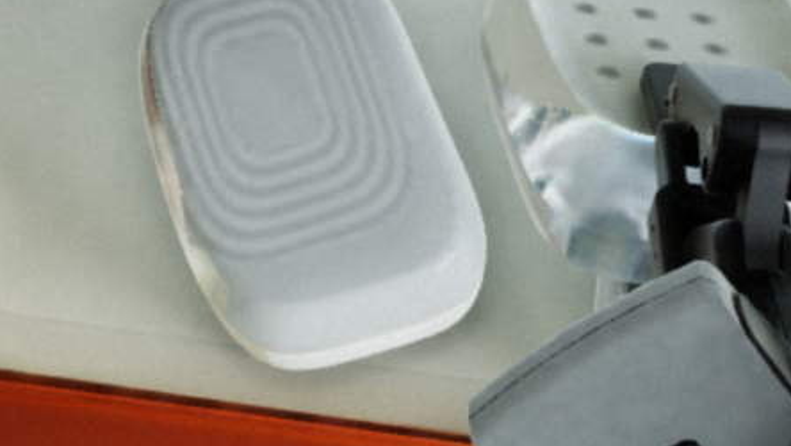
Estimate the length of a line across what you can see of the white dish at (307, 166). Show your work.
True size: about 8.9 cm
Edges: (167, 203), (439, 113)
Size in pixels = sqrt((439 - 167)^2 + (203 - 113)^2) = 287 px
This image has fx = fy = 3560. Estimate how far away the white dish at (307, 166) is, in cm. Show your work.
Depth = focal length * true size / size in pixels = 3560 * 8.9 / 287 = 110.4 cm
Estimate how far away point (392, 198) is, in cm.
109.3
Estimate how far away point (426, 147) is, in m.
1.101
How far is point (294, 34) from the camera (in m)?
1.115
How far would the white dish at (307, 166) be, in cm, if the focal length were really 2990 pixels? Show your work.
Depth = focal length * true size / size in pixels = 2990 * 8.9 / 287 = 92.7 cm
